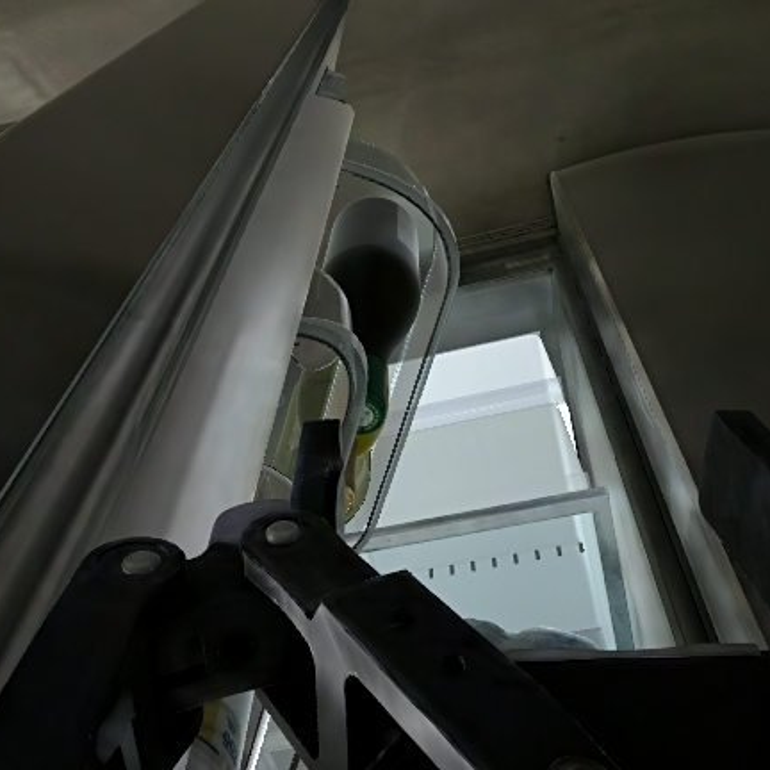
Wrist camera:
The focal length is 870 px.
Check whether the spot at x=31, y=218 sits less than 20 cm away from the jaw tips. no
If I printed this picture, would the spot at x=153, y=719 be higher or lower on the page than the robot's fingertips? lower
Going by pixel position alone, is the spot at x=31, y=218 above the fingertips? yes
